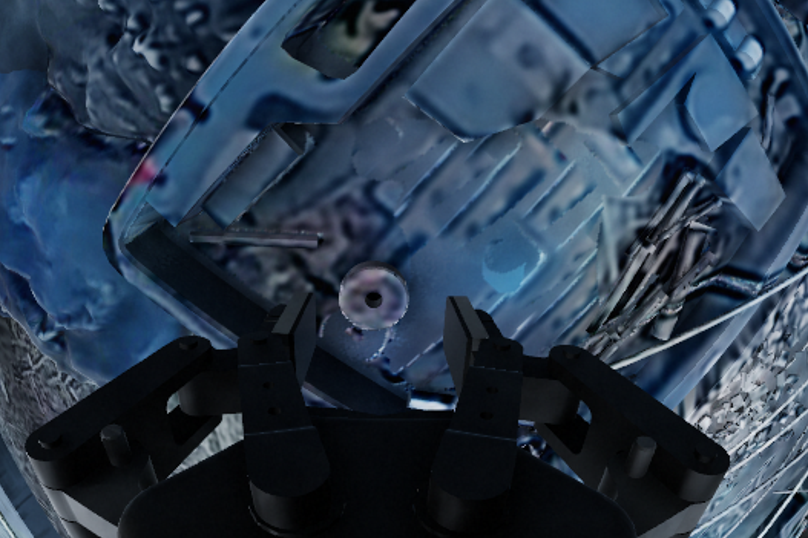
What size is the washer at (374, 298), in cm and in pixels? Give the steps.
True span ≈ 3.3 cm
Opposite edges: (374, 260), (374, 330)
Span in pixels = 330 - 260 = 70 px
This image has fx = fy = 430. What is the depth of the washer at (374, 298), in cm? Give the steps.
Distance = focal length × true span / span in pixels = 430 × 3.3 / 70 = 20.3 cm
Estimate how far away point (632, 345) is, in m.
0.214
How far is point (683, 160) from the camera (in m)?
0.191
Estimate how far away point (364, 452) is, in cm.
7.0
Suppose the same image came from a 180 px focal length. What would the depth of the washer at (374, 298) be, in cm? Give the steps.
Distance = focal length × true span / span in pixels = 180 × 3.3 / 70 = 8.5 cm
